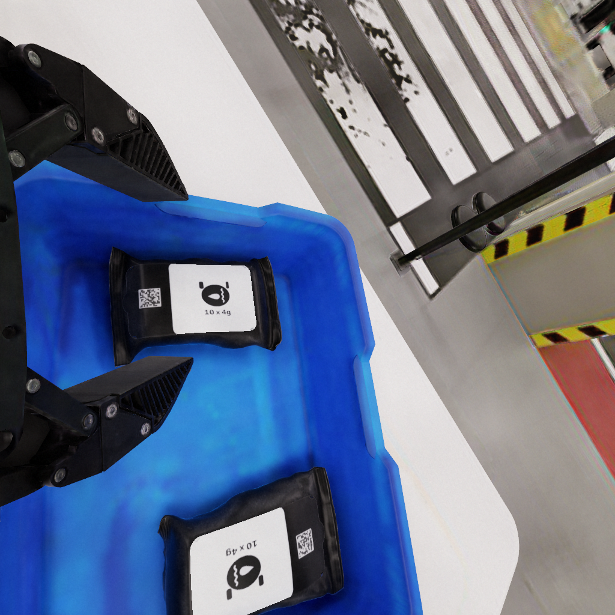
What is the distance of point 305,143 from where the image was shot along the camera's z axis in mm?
1506

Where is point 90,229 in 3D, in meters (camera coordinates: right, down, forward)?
(-0.143, -0.051, 0.212)

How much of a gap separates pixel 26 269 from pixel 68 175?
59mm

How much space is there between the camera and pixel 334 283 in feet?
0.925

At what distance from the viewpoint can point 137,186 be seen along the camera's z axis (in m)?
0.146

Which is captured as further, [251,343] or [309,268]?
[309,268]

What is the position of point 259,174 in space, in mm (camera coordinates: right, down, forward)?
(-52, -145, 350)

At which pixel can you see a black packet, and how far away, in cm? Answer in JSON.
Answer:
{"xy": [191, 310], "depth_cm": 23.6}

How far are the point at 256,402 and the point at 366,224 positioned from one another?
4.662ft

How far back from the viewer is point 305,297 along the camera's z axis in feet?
1.010

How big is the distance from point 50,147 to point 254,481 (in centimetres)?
25.0

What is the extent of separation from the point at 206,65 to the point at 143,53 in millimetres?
65

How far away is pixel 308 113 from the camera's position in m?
1.576

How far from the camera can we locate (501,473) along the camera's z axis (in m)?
1.584

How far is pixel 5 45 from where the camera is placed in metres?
0.083

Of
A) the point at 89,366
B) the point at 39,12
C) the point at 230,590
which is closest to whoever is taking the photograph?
the point at 230,590

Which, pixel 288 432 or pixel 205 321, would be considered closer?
pixel 205 321

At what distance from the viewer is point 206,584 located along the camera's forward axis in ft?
0.639
